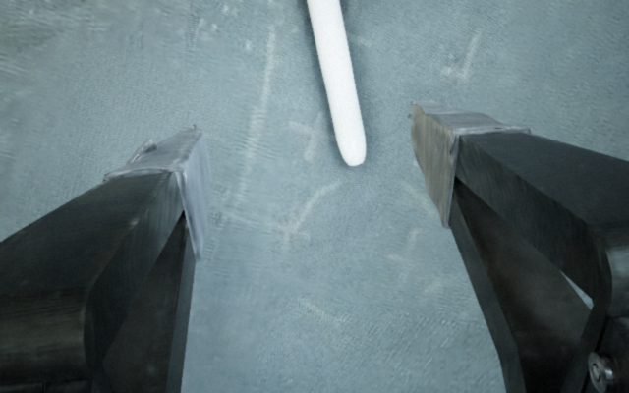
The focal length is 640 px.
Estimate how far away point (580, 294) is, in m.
0.299
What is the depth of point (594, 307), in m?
0.080
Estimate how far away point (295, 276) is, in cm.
26.8
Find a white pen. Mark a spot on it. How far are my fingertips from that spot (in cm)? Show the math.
Where the fingertips would meet: pixel (307, 119), depth ≈ 14.8 cm
White pen: pixel (330, 24), depth ≈ 23.5 cm
Forward = object depth - fingertip depth = 23.5 - 14.8 = 8.7 cm
Right of the fingertips ≈ 0.8 cm
Down from the fingertips ≈ -4.5 cm
Distance = √(forward² + right² + down²) = √(8.7² + 0.8² + (-4.5)²) = 9.8 cm
